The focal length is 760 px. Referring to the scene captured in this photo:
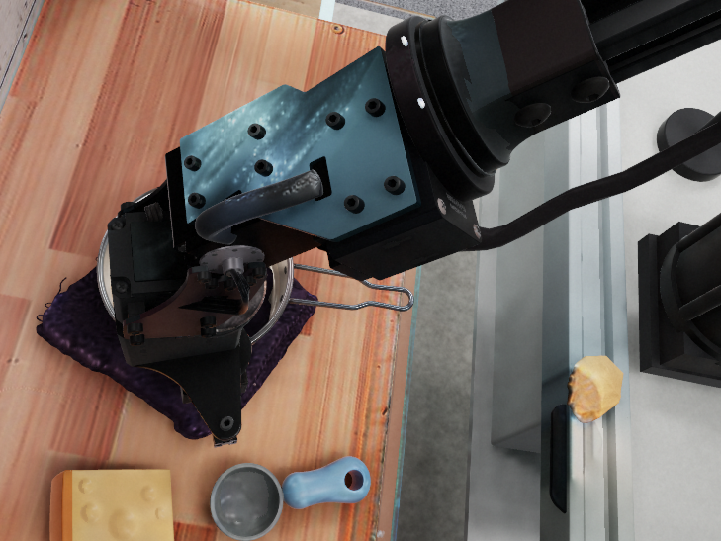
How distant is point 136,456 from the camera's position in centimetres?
38.3

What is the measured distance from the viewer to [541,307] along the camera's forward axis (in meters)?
0.746

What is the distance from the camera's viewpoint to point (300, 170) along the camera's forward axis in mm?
194

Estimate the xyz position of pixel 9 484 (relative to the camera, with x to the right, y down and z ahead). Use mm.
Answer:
(-172, 105, 366)

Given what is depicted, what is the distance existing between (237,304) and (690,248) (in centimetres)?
30.9

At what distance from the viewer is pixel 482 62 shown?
0.178 metres

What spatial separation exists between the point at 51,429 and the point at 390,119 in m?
0.281

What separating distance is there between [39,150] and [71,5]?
0.352ft

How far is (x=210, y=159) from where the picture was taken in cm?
21.1

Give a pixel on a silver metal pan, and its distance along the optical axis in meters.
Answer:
(284, 269), 0.401 meters

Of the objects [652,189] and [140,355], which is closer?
[140,355]

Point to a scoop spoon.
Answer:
[245,515]

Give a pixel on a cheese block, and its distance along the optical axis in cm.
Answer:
[79,497], 34.3 cm

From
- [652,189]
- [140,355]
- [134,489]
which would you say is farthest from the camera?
[652,189]

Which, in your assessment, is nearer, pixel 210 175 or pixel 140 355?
pixel 210 175

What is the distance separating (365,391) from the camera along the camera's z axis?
0.422 meters

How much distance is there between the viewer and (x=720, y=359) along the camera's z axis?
43.8 cm

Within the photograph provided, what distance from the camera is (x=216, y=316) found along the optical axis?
25.6 centimetres

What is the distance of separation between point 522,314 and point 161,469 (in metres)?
0.494

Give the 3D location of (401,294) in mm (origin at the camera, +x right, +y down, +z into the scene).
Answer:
(24, 14, 449)
